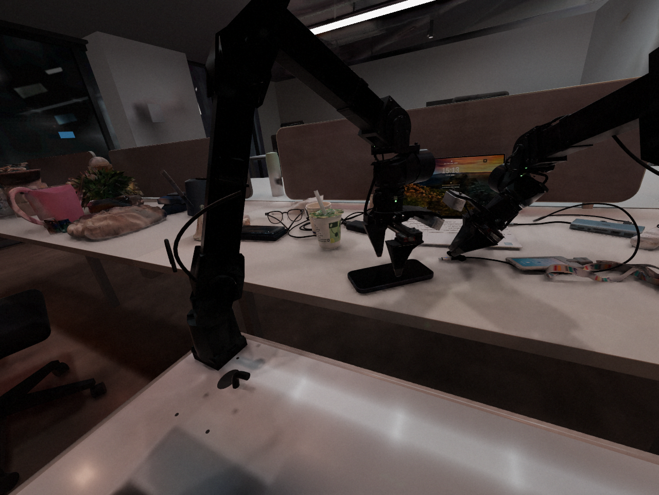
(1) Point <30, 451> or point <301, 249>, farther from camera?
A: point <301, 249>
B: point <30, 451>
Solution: B
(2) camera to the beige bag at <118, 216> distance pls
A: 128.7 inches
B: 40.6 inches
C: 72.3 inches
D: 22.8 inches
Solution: B
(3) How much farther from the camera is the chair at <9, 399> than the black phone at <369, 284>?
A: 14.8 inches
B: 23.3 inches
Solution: B
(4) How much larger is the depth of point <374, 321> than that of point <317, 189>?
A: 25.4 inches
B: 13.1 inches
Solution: B
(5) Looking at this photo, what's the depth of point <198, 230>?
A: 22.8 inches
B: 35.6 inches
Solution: B
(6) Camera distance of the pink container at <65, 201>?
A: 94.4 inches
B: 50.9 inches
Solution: B
